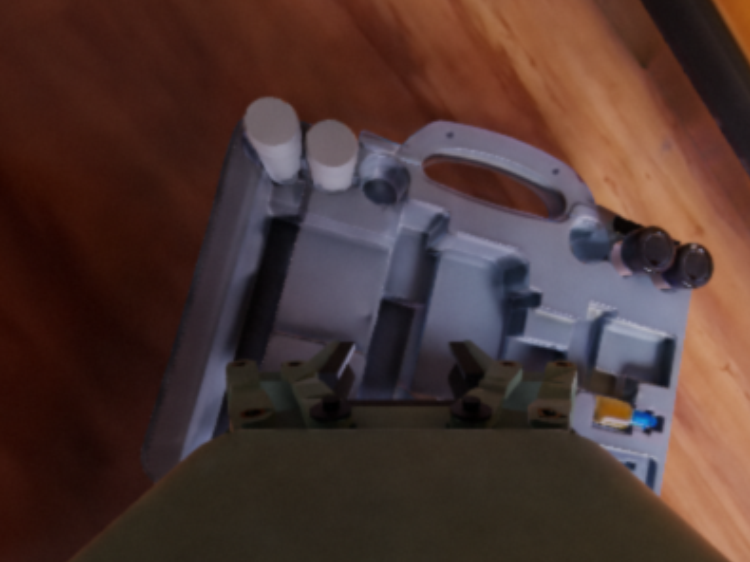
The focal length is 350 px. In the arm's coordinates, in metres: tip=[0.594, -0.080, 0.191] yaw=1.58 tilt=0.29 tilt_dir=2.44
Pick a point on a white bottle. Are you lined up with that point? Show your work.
White bottle: pixel (280, 169)
Where the gripper would land: (373, 349)
Gap right in the image ~ -0.071 m
Gap up in the image ~ 0.125 m
Image right, in the arm's axes = (cos(yaw), sin(yaw)) = (cos(1.58), sin(1.58)) = (-0.009, 1.000)
Image up, in the arm's axes = (-sin(yaw), cos(yaw)) = (-1.000, -0.009)
Move = gap right * image right + gap up * image up = -0.071 * (-0.009, 1.000) + 0.125 * (-1.000, -0.009) = (-0.124, -0.072) m
New position = tip + move = (0.594, -0.080) + (-0.124, -0.072) = (0.470, -0.152) m
Length of the move = sqrt((-0.124)**2 + (-0.072)**2) = 0.143 m
Lined up (within 0.02 m)? 0.143 >= 0.02, so no
